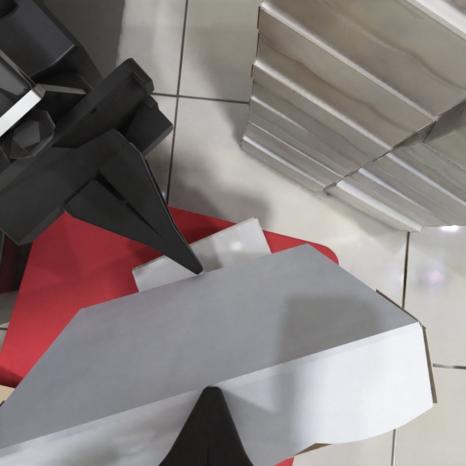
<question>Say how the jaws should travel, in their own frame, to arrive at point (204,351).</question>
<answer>Left by 0.003 m, then up by 0.004 m, then forward by 0.019 m.</answer>
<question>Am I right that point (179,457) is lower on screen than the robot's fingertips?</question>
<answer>Yes.</answer>
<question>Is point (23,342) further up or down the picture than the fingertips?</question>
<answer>Up.</answer>
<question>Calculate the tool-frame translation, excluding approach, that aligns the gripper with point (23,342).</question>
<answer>Left by 0.195 m, then down by 0.133 m.</answer>
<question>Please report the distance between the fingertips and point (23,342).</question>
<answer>0.316 m.</answer>
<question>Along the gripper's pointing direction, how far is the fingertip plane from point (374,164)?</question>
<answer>0.319 m.</answer>
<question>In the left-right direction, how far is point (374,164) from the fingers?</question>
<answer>Right by 0.172 m.</answer>
